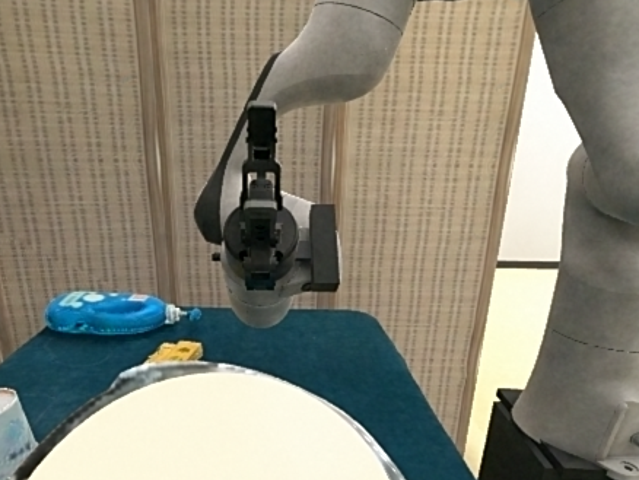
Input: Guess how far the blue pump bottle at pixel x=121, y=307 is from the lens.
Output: 30.2 inches
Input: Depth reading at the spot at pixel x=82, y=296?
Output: 30.5 inches
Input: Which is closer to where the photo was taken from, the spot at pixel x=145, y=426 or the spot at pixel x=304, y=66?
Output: The spot at pixel x=145, y=426
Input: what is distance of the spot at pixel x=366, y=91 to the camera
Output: 21.1 inches
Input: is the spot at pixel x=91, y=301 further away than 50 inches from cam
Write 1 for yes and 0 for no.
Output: 0
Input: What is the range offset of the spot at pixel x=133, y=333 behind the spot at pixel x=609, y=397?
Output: 10.4 inches
